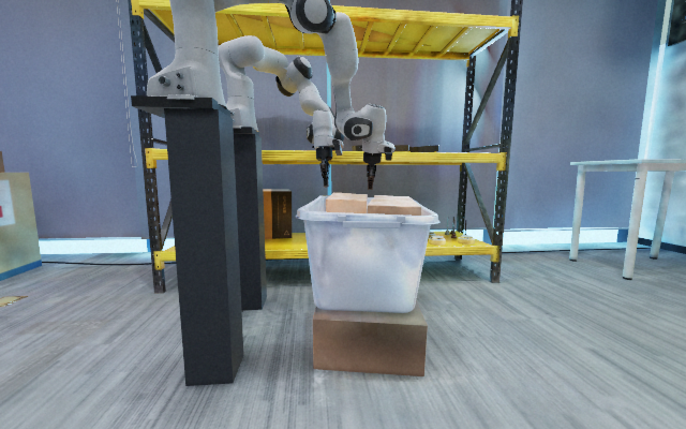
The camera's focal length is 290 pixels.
(1) Tell me whether the spot at pixel (375,147) is closer to the camera than the plastic bin at (353,279). True or false?
Solution: false
(2) whats closer to the camera the white table at (605,166) or the carton at (378,337)
Solution: the carton
(3) What distance separates the spot at pixel (504,331) from the camera?
Solution: 121.5 cm
(4) Can you tell how far the spot at pixel (262,300) is from the camera?
Solution: 140.8 cm
(5) How far is the spot at pixel (136,389) from me, looking through this camera?
Solution: 88.6 cm
(6) How far from the camera would you say the spot at pixel (244,135) is?
Solution: 129.0 cm
(7) Where along the depth axis is the spot at pixel (344,88), counting from the camera?
Solution: 112.2 cm
(8) What's the distance to the spot at pixel (647,402) from the camera position?
Solution: 84.1 cm
